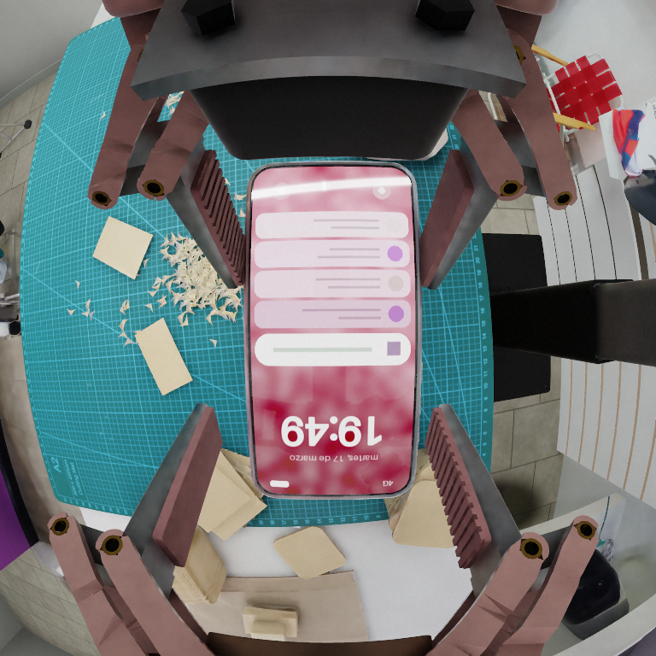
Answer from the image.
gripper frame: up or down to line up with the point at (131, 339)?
down
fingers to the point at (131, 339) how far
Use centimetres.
20.0
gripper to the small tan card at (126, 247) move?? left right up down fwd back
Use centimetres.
left: 16.9 / up: 4.3 / forward: 14.0
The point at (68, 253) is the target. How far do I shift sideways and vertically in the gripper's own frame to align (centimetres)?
left: 24.5 / up: 4.4
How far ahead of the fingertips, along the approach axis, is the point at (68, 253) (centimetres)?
14.4
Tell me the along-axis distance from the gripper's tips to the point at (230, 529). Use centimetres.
3.3
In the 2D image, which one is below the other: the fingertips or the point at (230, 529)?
the point at (230, 529)
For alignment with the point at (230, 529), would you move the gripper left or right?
left
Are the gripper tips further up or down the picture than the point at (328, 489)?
up
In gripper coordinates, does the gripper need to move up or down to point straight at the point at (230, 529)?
down
